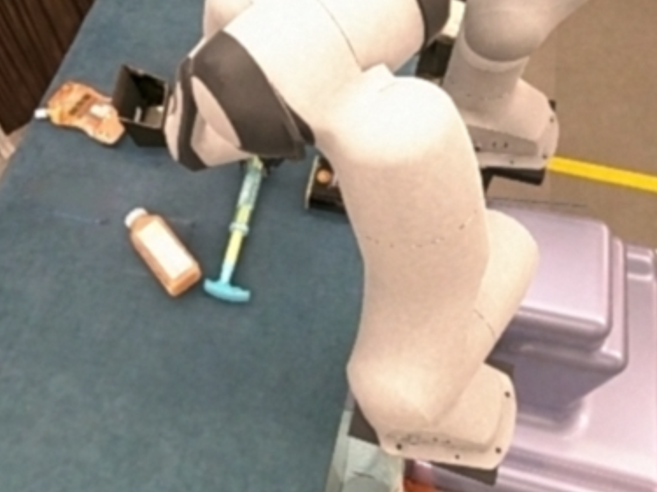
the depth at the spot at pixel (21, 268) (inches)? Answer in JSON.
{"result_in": 42.9}
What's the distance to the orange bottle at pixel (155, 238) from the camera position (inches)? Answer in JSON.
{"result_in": 41.6}
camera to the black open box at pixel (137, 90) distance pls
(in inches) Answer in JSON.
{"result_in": 47.1}
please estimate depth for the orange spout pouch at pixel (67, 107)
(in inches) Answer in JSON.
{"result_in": 47.8}
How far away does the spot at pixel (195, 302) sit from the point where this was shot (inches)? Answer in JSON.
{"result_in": 42.5}
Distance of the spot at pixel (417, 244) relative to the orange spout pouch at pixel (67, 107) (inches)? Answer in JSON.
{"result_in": 36.9}
